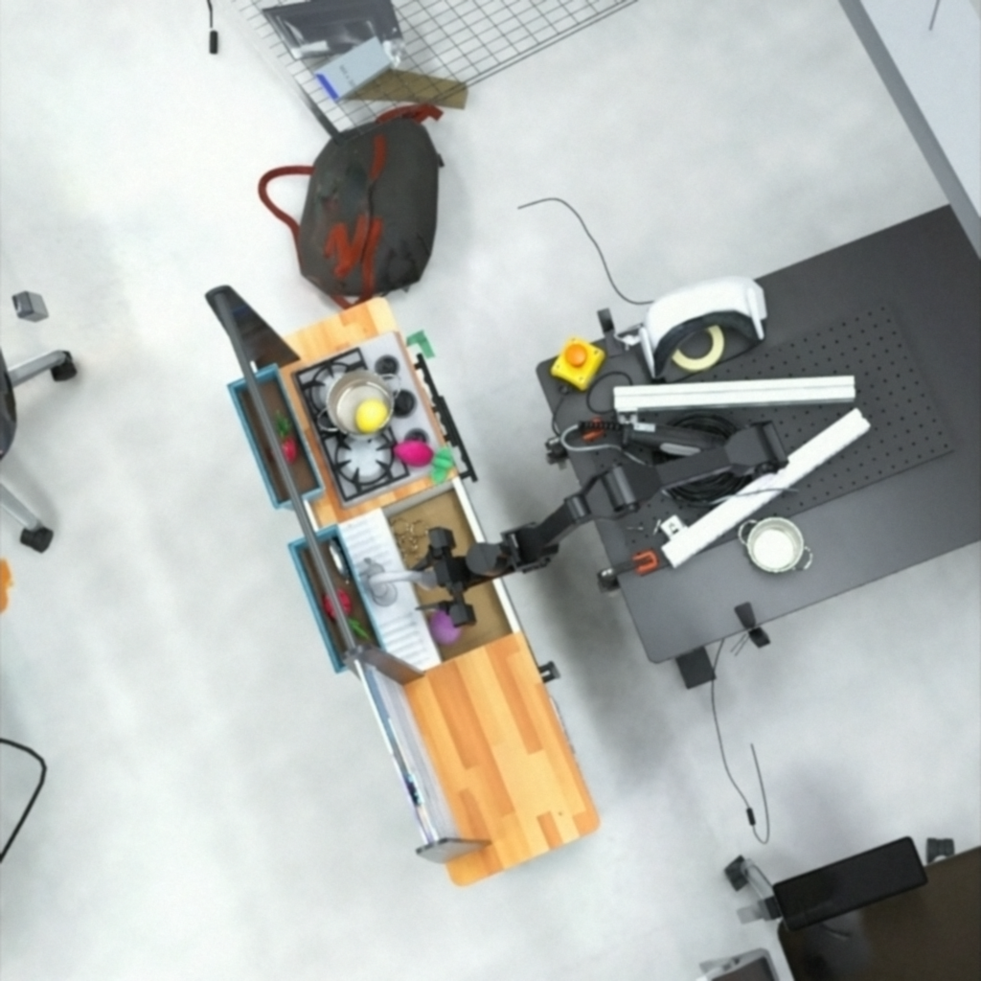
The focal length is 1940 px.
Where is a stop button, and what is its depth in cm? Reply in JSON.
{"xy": [574, 367], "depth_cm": 354.6}
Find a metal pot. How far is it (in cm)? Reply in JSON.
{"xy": [774, 550], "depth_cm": 349.6}
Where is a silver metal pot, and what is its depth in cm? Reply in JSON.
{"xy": [339, 404], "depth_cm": 374.7}
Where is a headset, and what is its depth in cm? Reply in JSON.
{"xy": [687, 305], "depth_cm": 351.3}
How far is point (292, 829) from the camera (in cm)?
420.7
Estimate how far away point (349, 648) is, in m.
3.173
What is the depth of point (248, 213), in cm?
449.9
